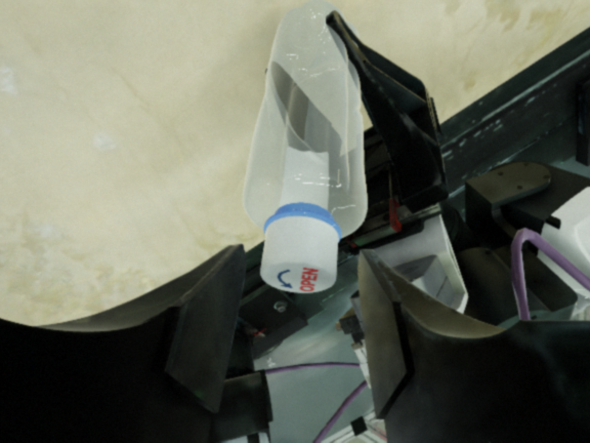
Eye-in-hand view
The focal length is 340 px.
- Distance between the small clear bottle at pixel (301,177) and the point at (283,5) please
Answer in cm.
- 20.9 centimetres
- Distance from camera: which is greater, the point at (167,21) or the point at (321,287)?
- the point at (167,21)
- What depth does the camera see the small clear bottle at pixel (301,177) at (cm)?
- 12.8 centimetres
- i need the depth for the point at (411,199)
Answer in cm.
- 17.0 centimetres
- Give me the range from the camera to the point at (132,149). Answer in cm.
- 31.1 centimetres
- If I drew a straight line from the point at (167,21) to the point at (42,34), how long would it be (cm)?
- 8.4 centimetres
